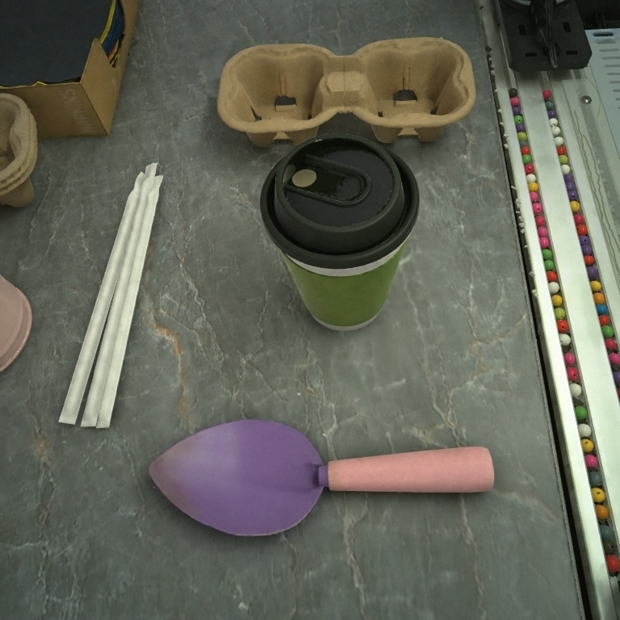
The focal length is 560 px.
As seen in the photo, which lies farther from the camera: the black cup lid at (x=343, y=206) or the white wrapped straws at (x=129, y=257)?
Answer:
The white wrapped straws.
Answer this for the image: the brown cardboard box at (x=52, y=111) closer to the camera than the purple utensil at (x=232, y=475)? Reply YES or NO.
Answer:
NO.
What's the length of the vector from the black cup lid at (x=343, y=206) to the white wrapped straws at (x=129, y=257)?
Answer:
21.5 centimeters.
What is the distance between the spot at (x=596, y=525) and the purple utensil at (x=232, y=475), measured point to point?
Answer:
22.3 centimeters.
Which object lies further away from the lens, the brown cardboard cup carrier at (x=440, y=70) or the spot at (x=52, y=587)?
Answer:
The brown cardboard cup carrier at (x=440, y=70).
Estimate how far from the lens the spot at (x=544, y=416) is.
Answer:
36.9 centimeters.
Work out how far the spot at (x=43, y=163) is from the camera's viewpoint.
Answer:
51.2 centimeters.
